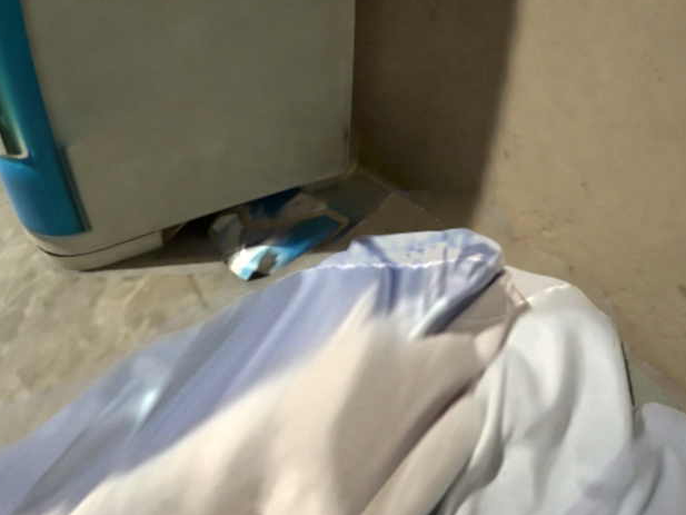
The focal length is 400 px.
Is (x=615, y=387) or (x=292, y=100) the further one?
(x=292, y=100)

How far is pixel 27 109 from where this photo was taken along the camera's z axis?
0.220 meters

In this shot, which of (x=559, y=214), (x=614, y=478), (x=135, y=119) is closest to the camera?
(x=614, y=478)

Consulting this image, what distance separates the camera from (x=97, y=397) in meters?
0.214

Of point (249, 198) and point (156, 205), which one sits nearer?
point (156, 205)

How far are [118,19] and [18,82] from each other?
0.295ft

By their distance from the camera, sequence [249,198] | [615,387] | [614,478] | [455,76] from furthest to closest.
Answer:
1. [249,198]
2. [455,76]
3. [615,387]
4. [614,478]

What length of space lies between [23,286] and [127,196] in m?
0.151

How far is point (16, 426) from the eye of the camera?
0.671ft

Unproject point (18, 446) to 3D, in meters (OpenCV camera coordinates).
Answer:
(-0.190, 0.118, 0.166)

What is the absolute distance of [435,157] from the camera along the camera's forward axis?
399 millimetres

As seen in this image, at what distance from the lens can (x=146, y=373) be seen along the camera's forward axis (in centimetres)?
24.1

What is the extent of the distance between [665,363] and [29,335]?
55.1 centimetres

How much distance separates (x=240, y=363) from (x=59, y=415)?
126mm

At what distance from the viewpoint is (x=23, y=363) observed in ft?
0.806

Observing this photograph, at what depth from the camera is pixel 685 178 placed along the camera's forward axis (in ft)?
0.694

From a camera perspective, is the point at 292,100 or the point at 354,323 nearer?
the point at 354,323

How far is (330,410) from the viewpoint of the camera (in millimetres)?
184

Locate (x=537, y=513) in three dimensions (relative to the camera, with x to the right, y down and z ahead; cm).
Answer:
(12.8, 15.8, 19.8)

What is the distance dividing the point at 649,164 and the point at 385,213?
27.3cm

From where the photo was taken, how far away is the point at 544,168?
1.010 feet

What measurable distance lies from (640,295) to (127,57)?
44.9 centimetres

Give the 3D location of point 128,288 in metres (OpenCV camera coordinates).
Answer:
(-0.191, 0.029, 0.322)
